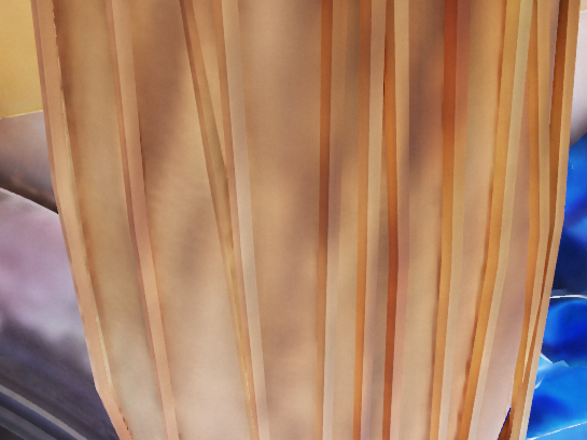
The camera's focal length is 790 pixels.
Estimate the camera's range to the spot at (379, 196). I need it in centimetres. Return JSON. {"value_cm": 7.1}
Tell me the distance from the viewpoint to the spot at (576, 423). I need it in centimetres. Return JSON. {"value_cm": 33.3}
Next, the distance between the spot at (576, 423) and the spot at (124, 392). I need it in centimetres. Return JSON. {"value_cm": 27.4}
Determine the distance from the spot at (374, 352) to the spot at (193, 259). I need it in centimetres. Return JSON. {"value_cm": 2.2}
